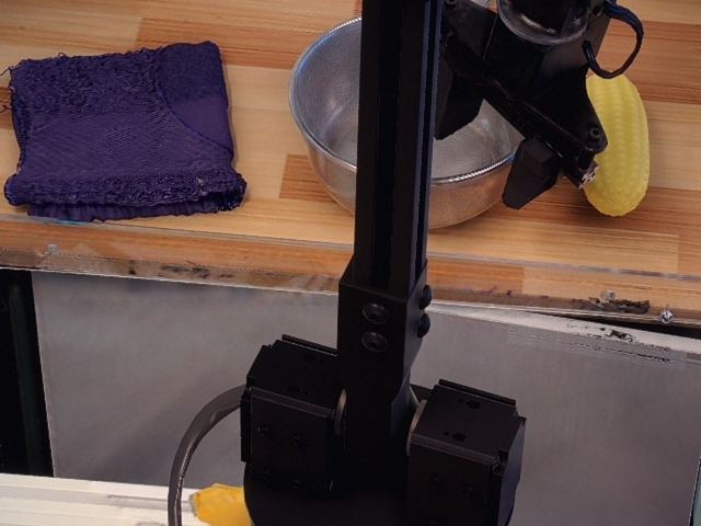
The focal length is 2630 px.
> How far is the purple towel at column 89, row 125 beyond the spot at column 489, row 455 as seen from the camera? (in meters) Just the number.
0.32
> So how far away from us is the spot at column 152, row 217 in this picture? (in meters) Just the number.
1.20
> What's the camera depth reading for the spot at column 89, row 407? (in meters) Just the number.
1.27
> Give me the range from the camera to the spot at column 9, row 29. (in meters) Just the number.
1.29
